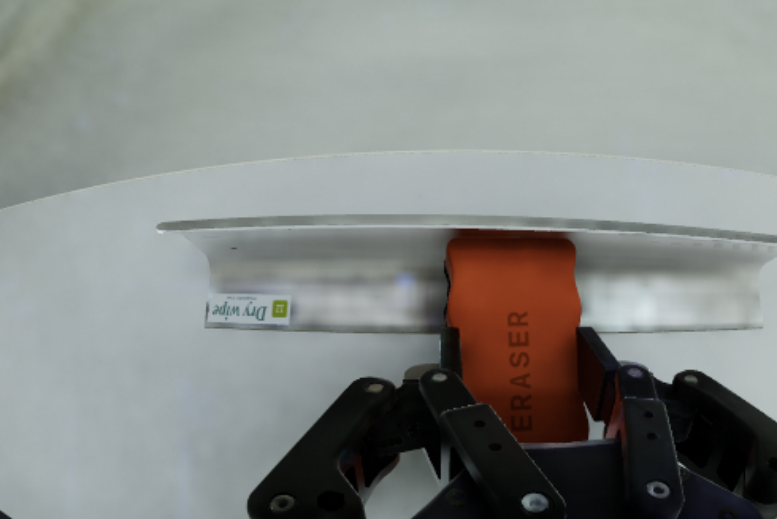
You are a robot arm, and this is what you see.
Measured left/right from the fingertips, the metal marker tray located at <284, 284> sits 10.7 cm to the left.
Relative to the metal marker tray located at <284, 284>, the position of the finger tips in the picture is lower.
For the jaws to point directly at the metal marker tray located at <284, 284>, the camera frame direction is up.
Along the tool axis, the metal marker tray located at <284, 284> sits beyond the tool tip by 3.5 cm.
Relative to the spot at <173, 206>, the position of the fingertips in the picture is lower.
